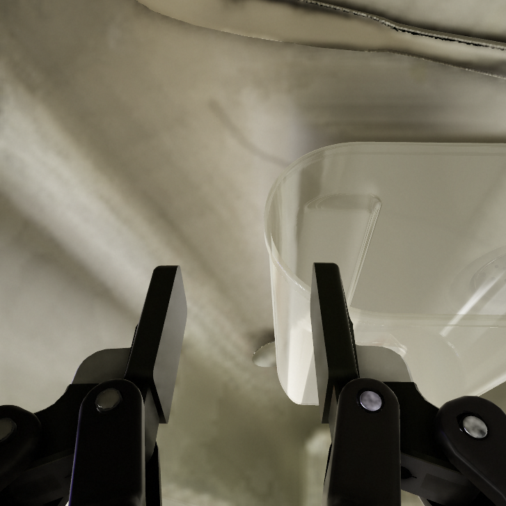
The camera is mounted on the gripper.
<question>The gripper must shift which way to line up with point (1, 148), left or right?</question>
<answer>left</answer>
<question>Given the gripper's current pointing direction, how far ahead of the fingertips is the table knife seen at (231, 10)? In millimeters, please. Number only.</question>
<answer>92</answer>
<question>fingertips to point (265, 112) under 50 mm?</question>
<answer>no</answer>
<question>How far do I need to slide sideways to line up with the table knife? In millimeters, please.</question>
<answer>left: 8</answer>
<question>would 200 mm of forward travel leave the gripper short of point (1, 148)</question>
<answer>no</answer>
<question>How far is point (231, 273) from where the fingertips are? In millimeters, please. Number only.</question>
<answer>189</answer>
